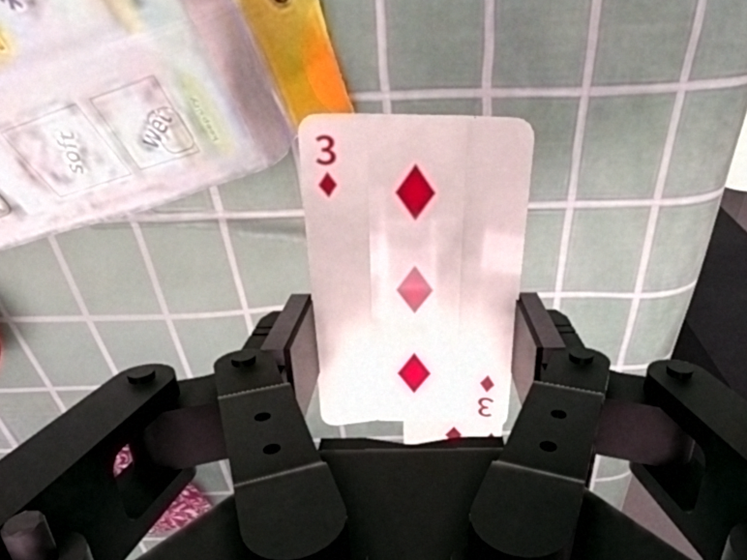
Tell me how much farther the gripper must advance to line up with point [164, 27]. I need it in m. Roughly is fine. Format: JSON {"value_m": 0.04}
Tell me how much farther the gripper must advance to line up with point [39, 25]. I need it in m. Roughly is fine. Format: JSON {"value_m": 0.04}
side-to-side offset of point [164, 27] from fingertips
I need it in m. Roughly is fine. Format: JSON Use signs: + is right. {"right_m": -0.07}
Tell me the sideways distance I'd have to cover to line up with point [39, 25]. I need it in m. Roughly is fine. Format: JSON Count right as positive. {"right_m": -0.11}
need the TCP aimed at point [164, 27], camera frame up or down? Format: JSON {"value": "up"}
Please tell me how far I should go up or down in the gripper's own frame to center on point [39, 25]. I need it in m. Roughly is fine. Format: JSON Count down as positive. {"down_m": -0.08}
